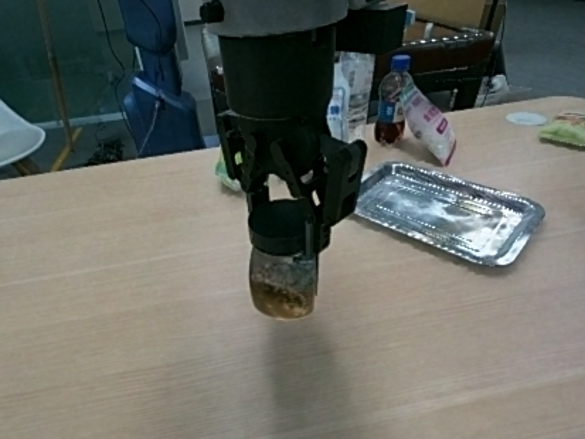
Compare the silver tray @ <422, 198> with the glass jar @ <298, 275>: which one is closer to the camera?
Pretty sure it's the glass jar.

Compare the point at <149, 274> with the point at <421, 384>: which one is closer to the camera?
Pretty sure it's the point at <421, 384>.

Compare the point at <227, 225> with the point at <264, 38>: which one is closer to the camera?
Pretty sure it's the point at <264, 38>.

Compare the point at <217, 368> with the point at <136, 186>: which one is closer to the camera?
Pretty sure it's the point at <217, 368>.

